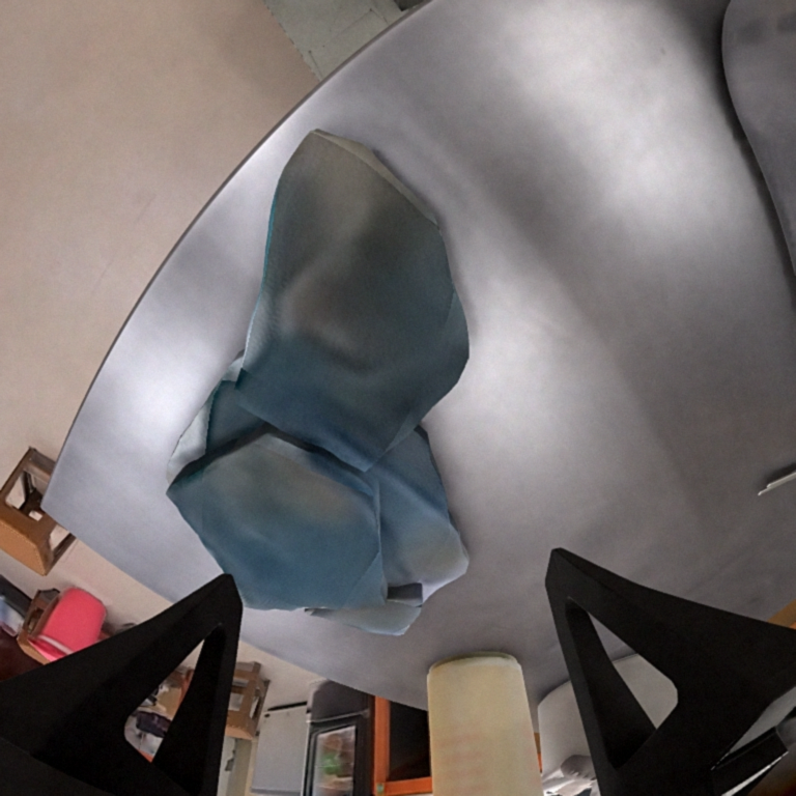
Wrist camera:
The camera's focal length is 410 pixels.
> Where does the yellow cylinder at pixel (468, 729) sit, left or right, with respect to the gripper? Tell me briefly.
Going by the photo, right.
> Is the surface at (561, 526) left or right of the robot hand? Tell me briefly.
Right for the surface at (561, 526).
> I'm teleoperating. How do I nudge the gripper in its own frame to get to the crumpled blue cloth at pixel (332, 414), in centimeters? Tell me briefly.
Roughly 2.2 cm left, 2.5 cm up and 6.9 cm forward.
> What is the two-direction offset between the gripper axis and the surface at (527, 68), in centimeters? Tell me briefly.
5.1 cm right and 16.0 cm up, then it's aligned.
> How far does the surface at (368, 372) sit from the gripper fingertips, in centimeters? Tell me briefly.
I'd put it at 7.8 cm.
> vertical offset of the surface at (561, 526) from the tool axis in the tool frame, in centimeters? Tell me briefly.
Go 6.3 cm down.
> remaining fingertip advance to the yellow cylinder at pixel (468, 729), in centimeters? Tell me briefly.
6.5 cm from the fingertips.
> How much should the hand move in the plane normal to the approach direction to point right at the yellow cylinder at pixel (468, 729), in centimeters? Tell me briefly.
It's 6.0 cm right and 24.1 cm down.
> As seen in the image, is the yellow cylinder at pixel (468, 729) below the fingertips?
Yes.
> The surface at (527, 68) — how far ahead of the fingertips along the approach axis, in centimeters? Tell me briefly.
That'd be 5.9 cm.
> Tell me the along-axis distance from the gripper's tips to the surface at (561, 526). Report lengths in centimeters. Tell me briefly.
10.3 cm.
